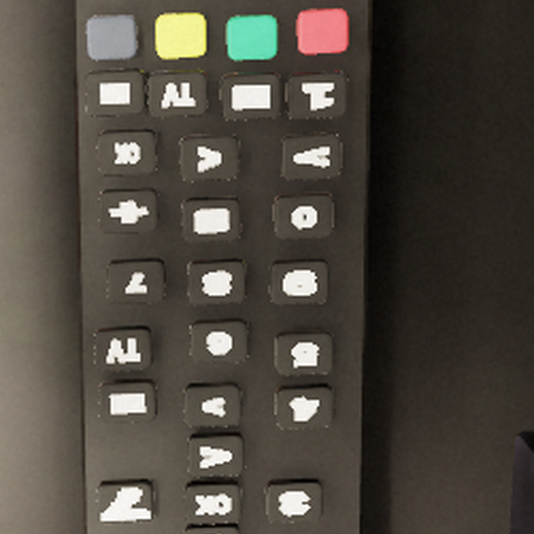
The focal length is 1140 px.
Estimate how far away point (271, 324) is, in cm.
17.0
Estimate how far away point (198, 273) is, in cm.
16.7
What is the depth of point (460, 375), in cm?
18.8
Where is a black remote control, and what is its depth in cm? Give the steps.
Position in the image: (258, 147)
Edge pixels: (78, 332), (365, 332)
Size in pixels = 365 - 78 = 287 px
Physical size ≈ 4.3 cm
Depth = focal length × physical size / size in pixels = 1140 × 4.3 / 287 = 17.1 cm
